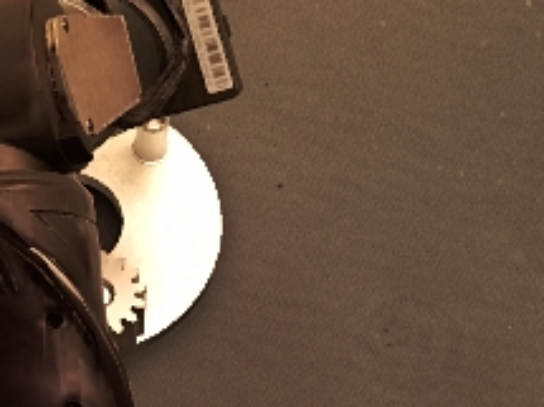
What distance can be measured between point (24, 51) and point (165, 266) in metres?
0.304

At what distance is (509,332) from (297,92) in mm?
153

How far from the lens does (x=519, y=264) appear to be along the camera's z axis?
119.6 cm

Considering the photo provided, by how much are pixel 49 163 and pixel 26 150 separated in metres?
0.010

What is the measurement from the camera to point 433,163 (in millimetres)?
1221

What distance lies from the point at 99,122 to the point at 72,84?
0.027 meters

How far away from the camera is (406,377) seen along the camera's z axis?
116.2 cm

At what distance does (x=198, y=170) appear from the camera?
1.200m

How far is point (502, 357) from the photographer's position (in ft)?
3.840

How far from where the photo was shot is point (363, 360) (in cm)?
116.5

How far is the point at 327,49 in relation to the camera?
124.9cm

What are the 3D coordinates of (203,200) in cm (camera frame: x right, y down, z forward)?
(-3.0, -0.1, 119.2)

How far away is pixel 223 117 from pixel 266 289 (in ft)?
0.300

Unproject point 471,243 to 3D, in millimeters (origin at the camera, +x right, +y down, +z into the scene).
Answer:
(89, 18, 1200)

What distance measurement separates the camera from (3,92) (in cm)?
88.0

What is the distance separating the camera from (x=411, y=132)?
1.228m

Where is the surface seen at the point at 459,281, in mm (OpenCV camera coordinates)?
(83, 35, 1189)
